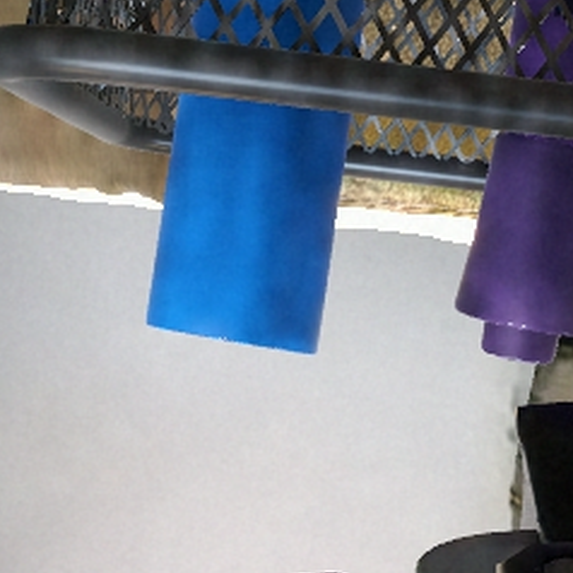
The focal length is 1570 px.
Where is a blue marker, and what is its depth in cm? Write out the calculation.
Location: (275, 164)
Endpoints: (164, 209), (334, 235)
Apparent size = √((334 - 164)² + (235 - 209)²) = 172 px
Actual size ≈ 1.8 cm
Distance = focal length · actual size / apparent size = 1570 · 1.8 / 172 = 16.4 cm
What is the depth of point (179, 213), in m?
0.164
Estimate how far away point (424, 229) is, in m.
0.584
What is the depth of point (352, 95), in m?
0.129
